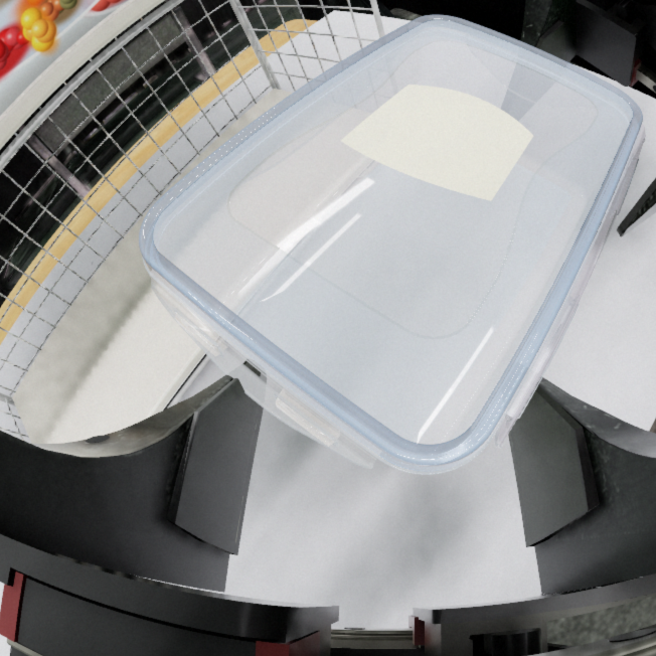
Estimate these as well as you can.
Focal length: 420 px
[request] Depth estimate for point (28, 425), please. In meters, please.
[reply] 0.293 m.
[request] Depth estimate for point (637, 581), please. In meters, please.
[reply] 0.059 m.
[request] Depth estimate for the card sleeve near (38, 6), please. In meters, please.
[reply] 0.098 m.
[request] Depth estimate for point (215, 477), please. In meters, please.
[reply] 0.106 m.
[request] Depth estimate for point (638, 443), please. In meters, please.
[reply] 0.067 m.
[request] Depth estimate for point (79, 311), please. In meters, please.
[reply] 0.320 m.
